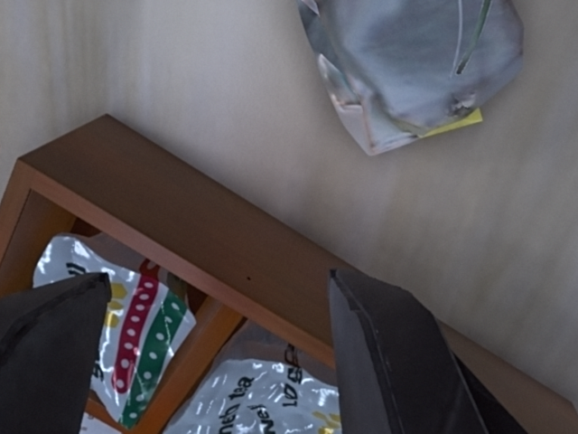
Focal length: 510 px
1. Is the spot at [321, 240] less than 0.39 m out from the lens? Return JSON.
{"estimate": true}
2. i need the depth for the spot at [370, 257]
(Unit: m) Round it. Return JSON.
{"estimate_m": 0.18}
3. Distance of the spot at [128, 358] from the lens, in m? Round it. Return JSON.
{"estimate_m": 0.15}
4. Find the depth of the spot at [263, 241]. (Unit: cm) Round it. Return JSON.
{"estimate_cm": 15}
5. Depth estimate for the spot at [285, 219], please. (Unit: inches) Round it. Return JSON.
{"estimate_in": 7}
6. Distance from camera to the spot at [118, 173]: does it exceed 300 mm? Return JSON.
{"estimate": false}
